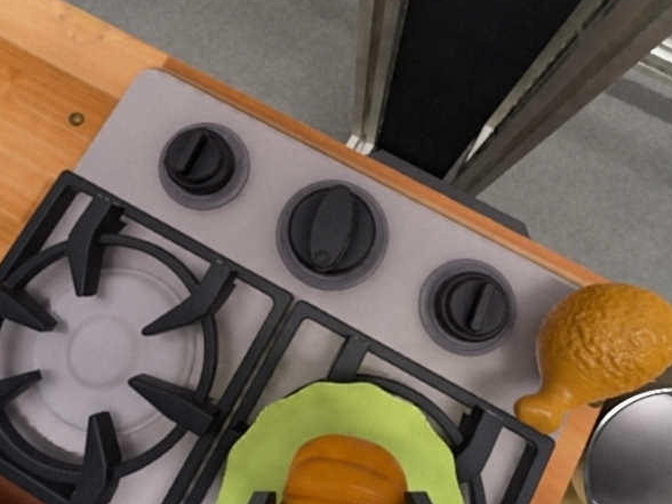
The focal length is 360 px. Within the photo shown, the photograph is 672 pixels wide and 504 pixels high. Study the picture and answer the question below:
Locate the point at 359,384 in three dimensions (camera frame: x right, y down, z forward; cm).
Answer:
(1.0, 5.9, 15.6)

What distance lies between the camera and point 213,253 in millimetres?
190

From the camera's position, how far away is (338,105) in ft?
2.784

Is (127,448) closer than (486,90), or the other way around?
(127,448)

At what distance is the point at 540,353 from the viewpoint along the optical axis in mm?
170

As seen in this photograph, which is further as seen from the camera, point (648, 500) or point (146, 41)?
point (146, 41)

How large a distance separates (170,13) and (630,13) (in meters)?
0.980

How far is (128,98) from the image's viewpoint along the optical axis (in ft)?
0.713

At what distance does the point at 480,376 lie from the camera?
0.620ft

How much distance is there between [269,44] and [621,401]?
3.122 ft

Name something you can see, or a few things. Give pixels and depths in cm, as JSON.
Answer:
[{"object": "orange brown chicken drumstick", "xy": [610, 328], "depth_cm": 15.0}, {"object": "knob", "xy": [190, 156], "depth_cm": 18.6}]

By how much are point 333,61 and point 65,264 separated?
0.825m

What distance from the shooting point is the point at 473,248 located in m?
0.200

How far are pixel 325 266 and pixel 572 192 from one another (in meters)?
0.840

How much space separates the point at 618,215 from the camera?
79.5 cm

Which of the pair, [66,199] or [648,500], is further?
[648,500]

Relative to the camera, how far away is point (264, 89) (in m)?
0.858

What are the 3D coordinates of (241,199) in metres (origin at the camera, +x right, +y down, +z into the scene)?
(-0.054, -0.030, 0.206)
